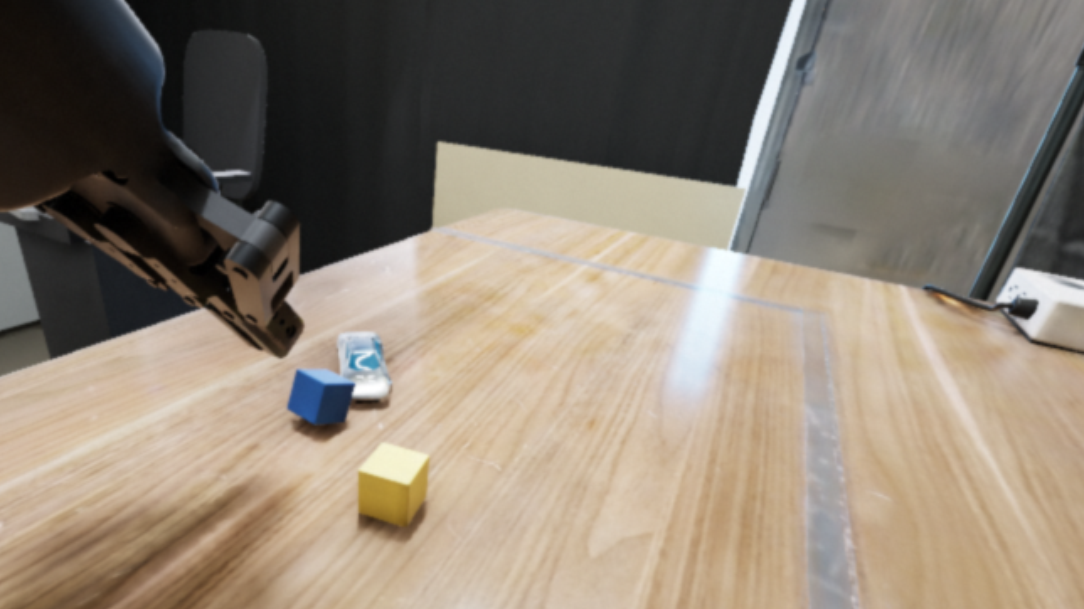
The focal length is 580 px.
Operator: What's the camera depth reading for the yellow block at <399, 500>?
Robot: about 26.9 cm
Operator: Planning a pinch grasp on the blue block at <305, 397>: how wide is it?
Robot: about 3.5 cm
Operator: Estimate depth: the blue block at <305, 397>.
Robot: about 33.4 cm
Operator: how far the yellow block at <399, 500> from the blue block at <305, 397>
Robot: about 10.0 cm
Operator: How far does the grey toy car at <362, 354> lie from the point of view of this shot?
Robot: about 39.0 cm
